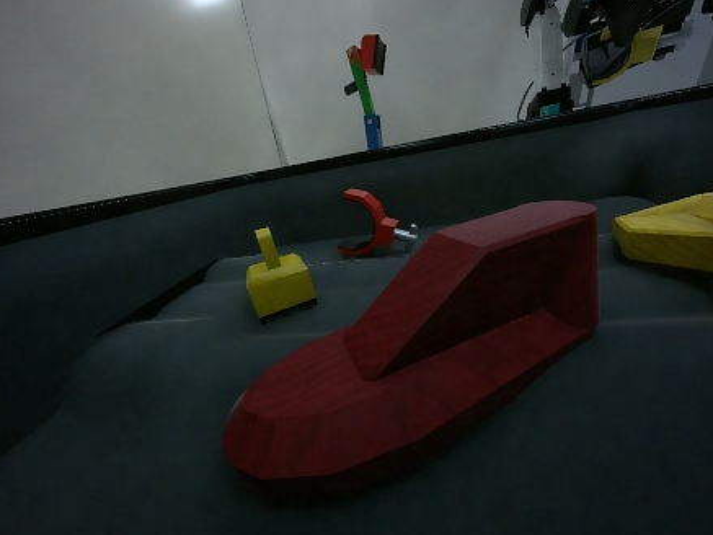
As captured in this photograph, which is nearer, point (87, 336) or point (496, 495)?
point (496, 495)

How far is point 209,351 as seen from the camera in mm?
146

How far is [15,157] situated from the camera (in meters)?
0.234

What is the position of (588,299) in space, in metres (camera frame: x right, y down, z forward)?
(0.104, 0.015, 0.111)

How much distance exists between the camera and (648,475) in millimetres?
81

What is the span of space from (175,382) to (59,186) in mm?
311

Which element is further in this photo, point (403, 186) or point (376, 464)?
point (403, 186)

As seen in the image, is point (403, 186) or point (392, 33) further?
point (392, 33)

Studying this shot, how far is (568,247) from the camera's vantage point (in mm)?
104

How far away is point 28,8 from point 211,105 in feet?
1.082

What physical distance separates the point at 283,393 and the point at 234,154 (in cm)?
72.4

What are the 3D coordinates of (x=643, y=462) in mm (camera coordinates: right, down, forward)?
(98, 67, 84)

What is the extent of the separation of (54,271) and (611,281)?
1.158 ft

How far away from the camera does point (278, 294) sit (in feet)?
0.599

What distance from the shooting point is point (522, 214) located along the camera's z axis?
4.51 inches

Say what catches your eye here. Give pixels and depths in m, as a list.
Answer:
- blue bracket (374,137): 0.501 m
- red c-shaped hook (380,222): 0.259 m

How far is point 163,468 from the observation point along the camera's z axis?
104 millimetres

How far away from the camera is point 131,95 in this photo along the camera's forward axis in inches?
14.53
